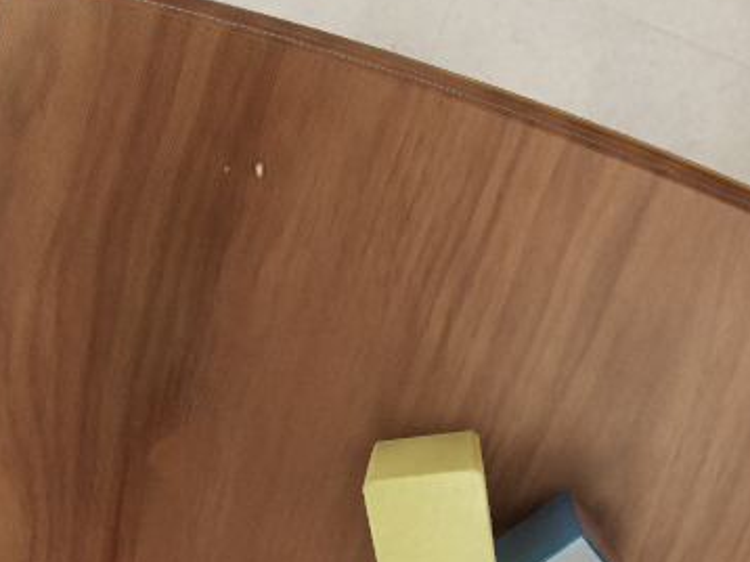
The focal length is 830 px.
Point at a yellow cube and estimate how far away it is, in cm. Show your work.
Position in the image: (428, 514)
Opposite edges: (369, 516), (488, 501)
Apparent size = √((488 − 369)² + (516 − 501)²) = 120 px
Physical size ≈ 2.9 cm
Distance = focal length × physical size ÷ apparent size = 830 × 2.9 ÷ 120 = 20.1 cm
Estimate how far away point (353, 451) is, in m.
0.224
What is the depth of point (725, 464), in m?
0.224
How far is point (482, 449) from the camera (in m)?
0.224
